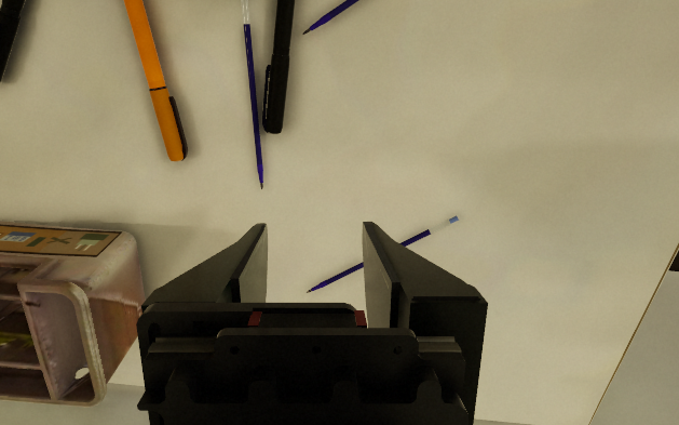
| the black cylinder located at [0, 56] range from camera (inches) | 10 |
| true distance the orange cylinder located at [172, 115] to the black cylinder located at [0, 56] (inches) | 4 |
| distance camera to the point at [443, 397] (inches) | 4 |
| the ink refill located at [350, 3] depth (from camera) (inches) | 10 |
